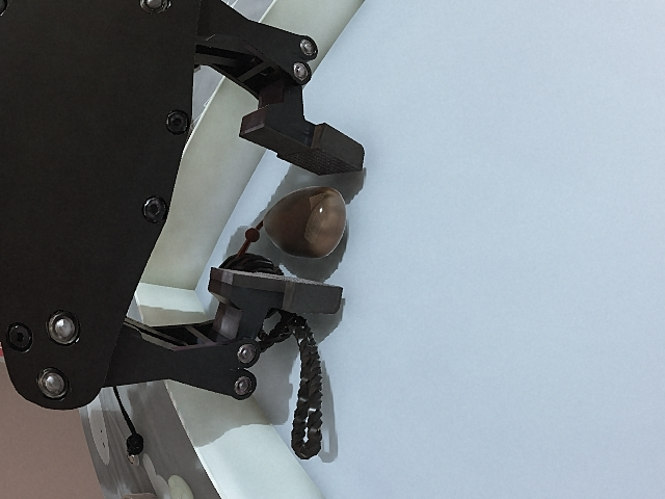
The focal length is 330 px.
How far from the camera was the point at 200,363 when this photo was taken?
0.062 metres

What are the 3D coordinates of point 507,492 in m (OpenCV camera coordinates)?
(0.043, 0.059, 0.057)

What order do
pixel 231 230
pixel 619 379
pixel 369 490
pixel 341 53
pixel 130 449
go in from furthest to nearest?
1. pixel 130 449
2. pixel 231 230
3. pixel 341 53
4. pixel 369 490
5. pixel 619 379

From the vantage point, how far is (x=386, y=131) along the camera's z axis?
0.098 metres

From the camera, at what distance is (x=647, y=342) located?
4.6 cm

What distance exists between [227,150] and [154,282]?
0.222 ft

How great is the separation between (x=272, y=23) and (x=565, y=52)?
9.9 centimetres

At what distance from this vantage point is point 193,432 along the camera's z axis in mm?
84

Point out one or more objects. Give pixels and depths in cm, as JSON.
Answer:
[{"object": "brown pendant", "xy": [316, 220], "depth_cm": 8.9}]

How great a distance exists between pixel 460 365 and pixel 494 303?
17mm

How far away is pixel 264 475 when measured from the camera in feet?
0.279

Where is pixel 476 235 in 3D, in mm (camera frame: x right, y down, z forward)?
(35, -3, 76)

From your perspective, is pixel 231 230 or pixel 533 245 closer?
pixel 533 245

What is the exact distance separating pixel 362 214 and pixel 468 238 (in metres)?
0.033

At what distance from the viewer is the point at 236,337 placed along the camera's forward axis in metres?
0.072

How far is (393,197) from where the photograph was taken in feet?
0.304

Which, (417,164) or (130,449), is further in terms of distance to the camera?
(130,449)

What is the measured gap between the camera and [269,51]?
0.068 metres
